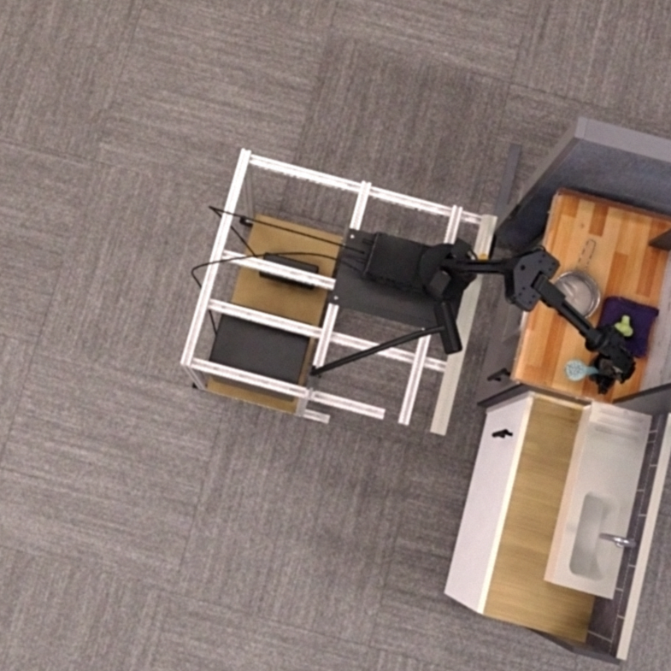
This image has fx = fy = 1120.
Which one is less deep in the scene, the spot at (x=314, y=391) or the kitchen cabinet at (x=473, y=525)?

the spot at (x=314, y=391)

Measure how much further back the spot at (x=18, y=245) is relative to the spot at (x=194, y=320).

approx. 0.61 metres

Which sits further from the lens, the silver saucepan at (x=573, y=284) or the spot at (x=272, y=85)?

the spot at (x=272, y=85)

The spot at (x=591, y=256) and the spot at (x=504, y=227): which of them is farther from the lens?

the spot at (x=504, y=227)

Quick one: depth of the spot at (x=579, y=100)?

approx. 2.98 metres

